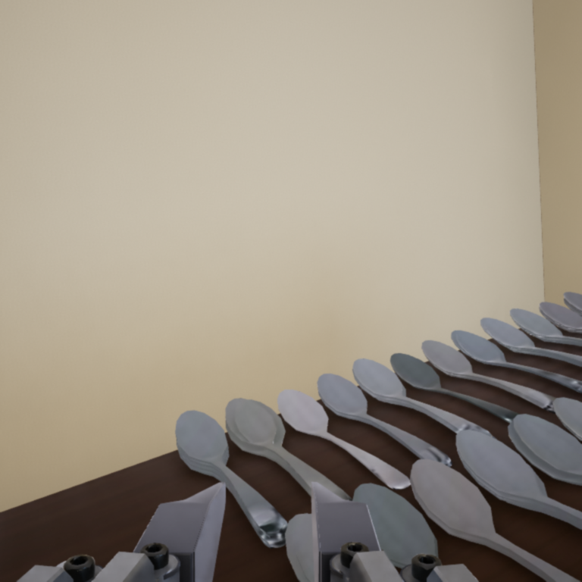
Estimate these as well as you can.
(1) Break down the path from the hand to the spot at <463, 516> into its three gripper-frame parts. (in inches) Count left and down and forward as positive.
Solution: [-4.9, 4.2, 8.7]
(2) How far is it, along the gripper's heading, from the fingertips to the spoon at <549, 454> in inches?
Solution: 11.0
(3) Before grasping the spoon at <549, 454>, does the gripper need to go left?
Solution: no
